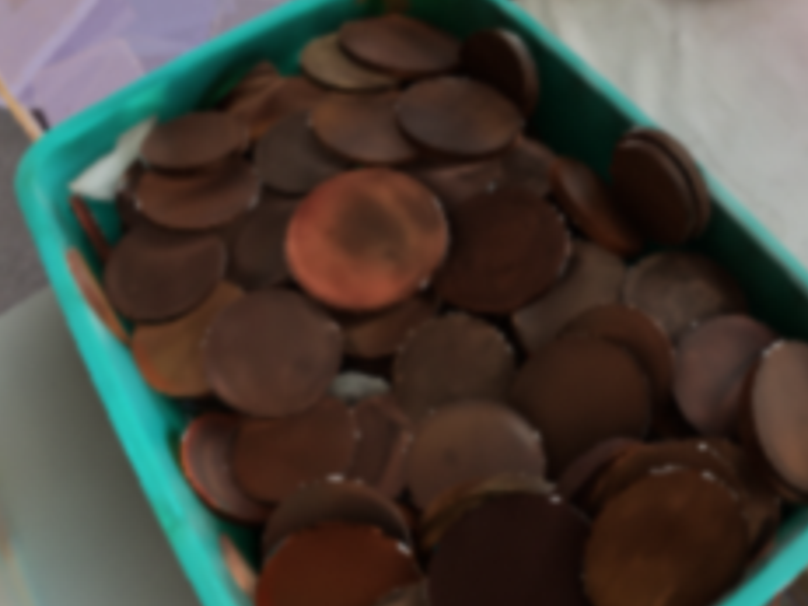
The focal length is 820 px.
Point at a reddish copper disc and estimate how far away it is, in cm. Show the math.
Pixel: (334, 243)
Edges: (287, 239), (443, 239)
Apparent size = 443 - 287 = 156 px
Actual size ≈ 9.3 cm
Depth = focal length * actual size / apparent size = 820 * 9.3 / 156 = 48.9 cm
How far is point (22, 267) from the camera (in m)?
1.522
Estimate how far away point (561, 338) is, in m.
0.420
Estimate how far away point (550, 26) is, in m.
0.666
